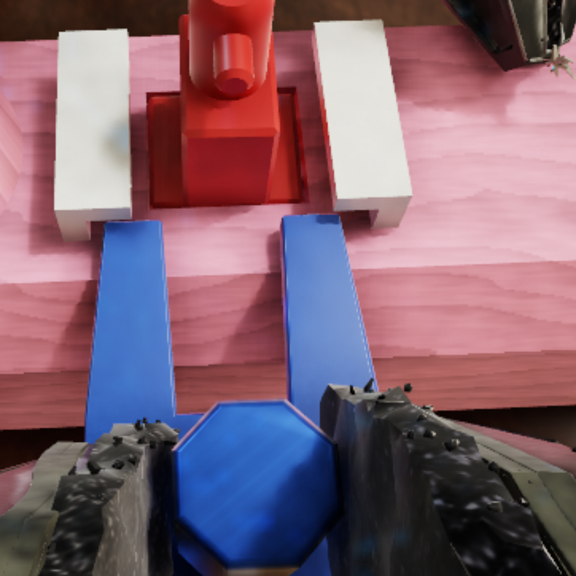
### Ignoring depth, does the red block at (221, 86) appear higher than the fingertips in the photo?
Yes.

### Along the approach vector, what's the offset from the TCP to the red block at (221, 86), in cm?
Along where the gripper points, the separation between its tips and the red block at (221, 86) is 1.6 centimeters.

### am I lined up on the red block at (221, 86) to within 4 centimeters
Yes.

